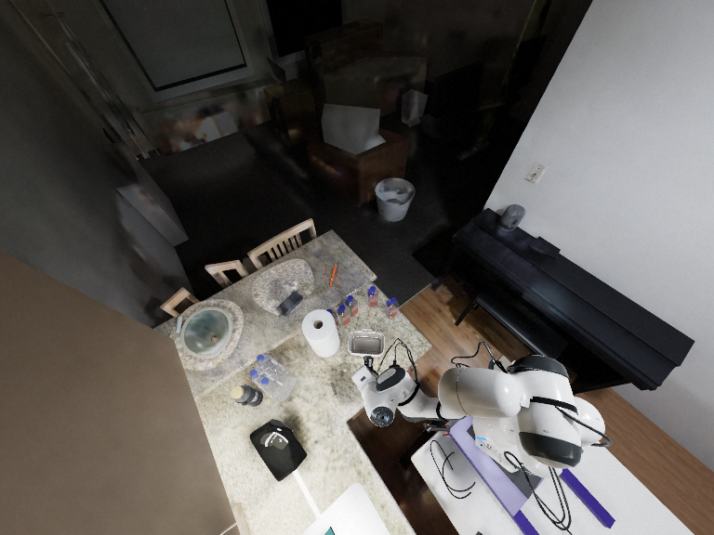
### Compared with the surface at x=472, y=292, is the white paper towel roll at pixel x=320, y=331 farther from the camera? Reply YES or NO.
NO.

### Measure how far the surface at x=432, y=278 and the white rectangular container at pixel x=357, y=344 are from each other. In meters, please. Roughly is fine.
1.5 meters.

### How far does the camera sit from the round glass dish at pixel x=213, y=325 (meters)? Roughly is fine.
1.3 meters.

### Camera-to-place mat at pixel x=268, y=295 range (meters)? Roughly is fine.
1.4 meters.

